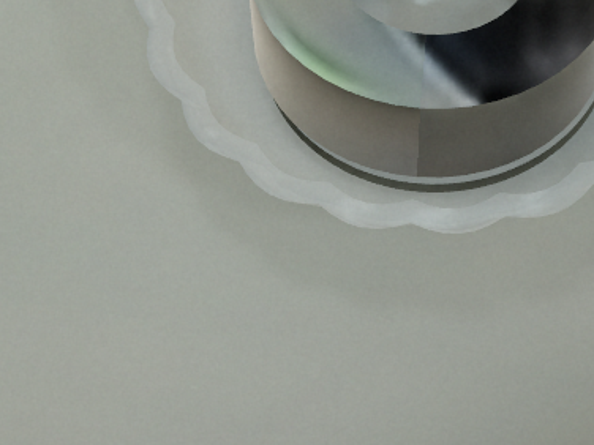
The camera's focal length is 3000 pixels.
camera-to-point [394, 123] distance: 16.4 inches
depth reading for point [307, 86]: 16.5 inches
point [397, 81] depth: 16.3 inches
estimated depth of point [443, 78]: 16.3 inches
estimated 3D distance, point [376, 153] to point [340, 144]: 0.2 inches
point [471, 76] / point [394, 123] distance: 0.5 inches
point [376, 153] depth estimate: 16.7 inches
